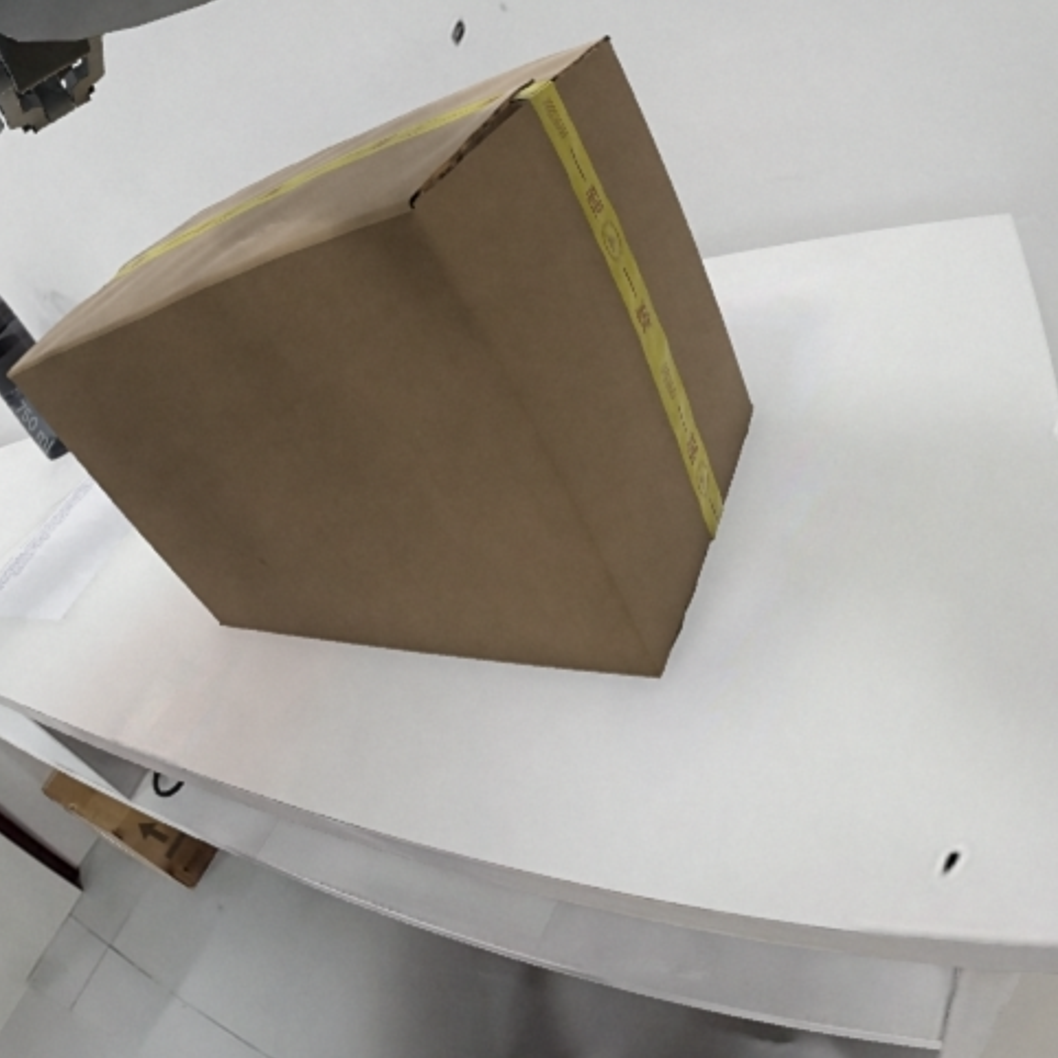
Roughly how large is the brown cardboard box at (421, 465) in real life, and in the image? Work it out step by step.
Physical span ≈ 20.8 cm
Endpoints: (290, 164), (507, 662)
Apparent span = √((507 − 290)² + (662 − 164)²) = 543 px
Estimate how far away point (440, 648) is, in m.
0.327
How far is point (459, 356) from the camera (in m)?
0.201
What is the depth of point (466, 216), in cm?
18.8
